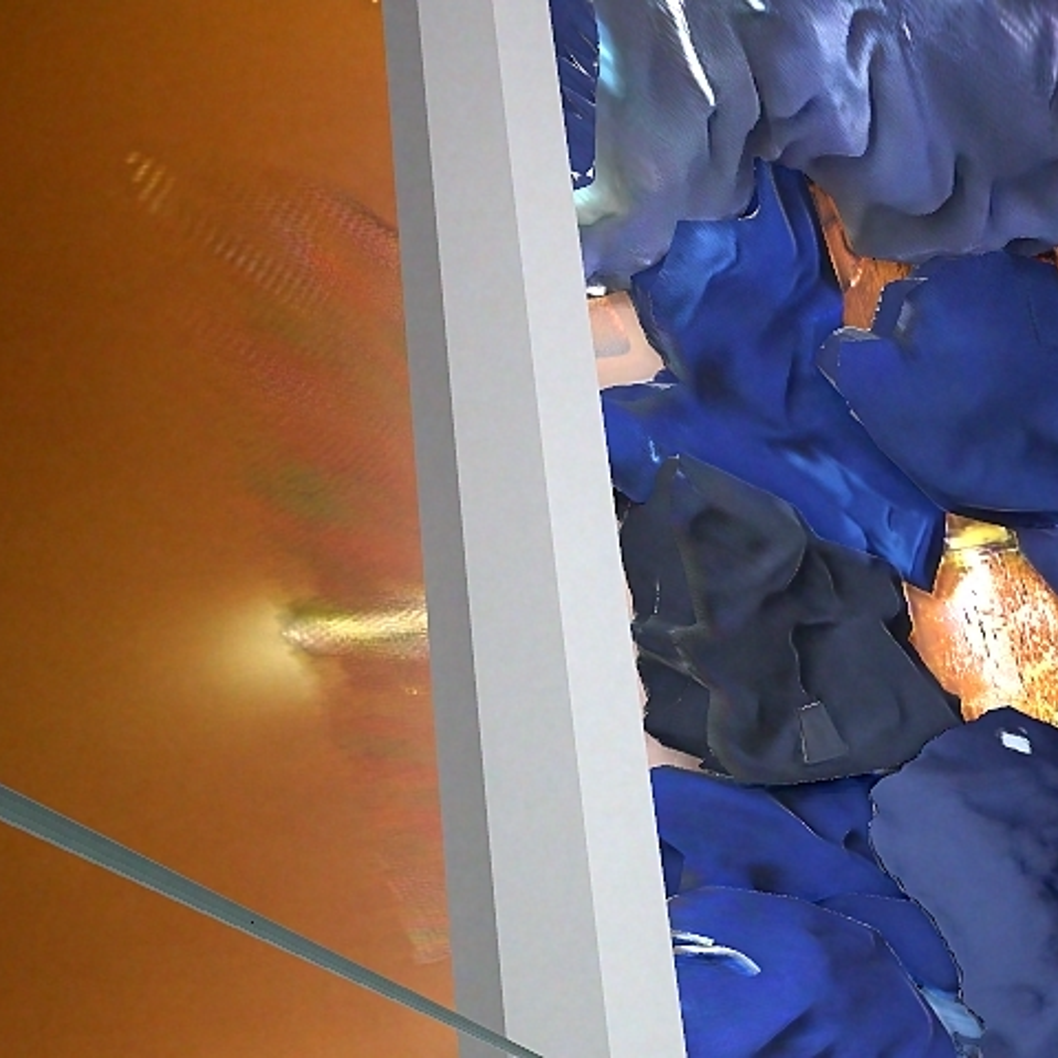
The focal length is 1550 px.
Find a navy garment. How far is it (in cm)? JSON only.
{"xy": [953, 413], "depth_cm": 230.9}
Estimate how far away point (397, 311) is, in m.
2.68
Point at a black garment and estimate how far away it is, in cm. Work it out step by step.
Position in the image: (805, 668)
Opposite edges: (774, 496), (811, 780)
Size in pixels = sqrt((811 - 774)^2 + (780 - 496)^2) = 286 px
True size: about 43.5 cm
Distance from the camera = focal length * true size / size in pixels = 1550 * 43.5 / 286 = 235.8 cm
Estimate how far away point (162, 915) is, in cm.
232.6
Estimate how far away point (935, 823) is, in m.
2.10
